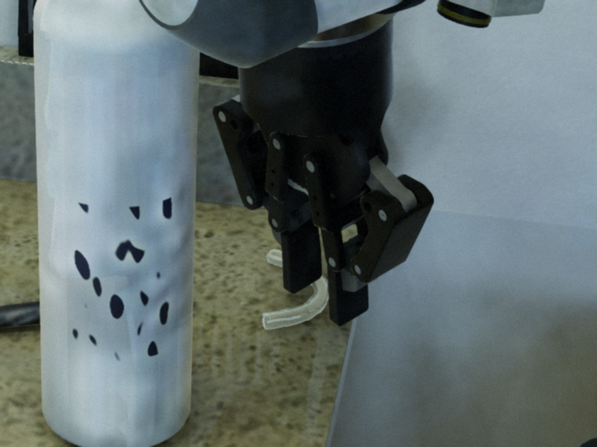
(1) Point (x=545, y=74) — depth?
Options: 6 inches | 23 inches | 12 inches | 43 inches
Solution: 43 inches
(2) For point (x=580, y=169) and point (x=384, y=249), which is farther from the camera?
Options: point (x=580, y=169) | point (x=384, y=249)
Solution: point (x=580, y=169)
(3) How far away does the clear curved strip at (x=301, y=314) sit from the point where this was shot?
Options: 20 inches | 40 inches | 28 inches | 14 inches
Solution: 40 inches
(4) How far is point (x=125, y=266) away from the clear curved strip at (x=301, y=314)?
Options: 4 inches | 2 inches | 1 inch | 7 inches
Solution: 7 inches
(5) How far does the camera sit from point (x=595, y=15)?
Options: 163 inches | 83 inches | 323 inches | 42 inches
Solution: 42 inches
